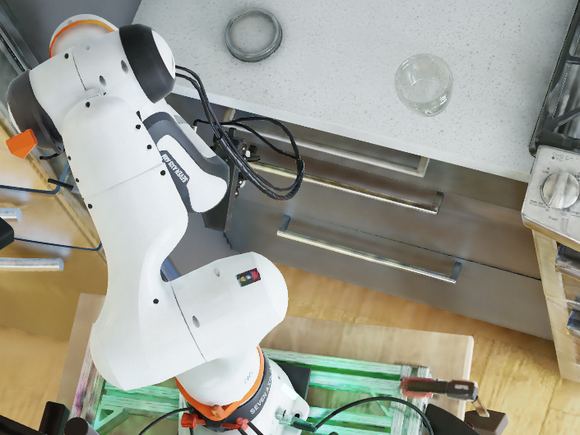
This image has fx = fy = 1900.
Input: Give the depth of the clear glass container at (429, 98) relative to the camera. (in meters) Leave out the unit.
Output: 2.80
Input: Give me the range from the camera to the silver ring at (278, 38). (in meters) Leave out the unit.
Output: 2.88
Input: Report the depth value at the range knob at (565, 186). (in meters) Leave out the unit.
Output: 2.68
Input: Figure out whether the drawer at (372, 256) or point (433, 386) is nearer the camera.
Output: point (433, 386)
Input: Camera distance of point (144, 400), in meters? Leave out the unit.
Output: 2.70
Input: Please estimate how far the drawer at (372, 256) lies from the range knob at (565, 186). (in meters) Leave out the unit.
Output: 0.69
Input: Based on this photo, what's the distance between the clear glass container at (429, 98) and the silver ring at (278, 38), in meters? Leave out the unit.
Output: 0.25
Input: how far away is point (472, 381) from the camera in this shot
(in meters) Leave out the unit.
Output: 2.58
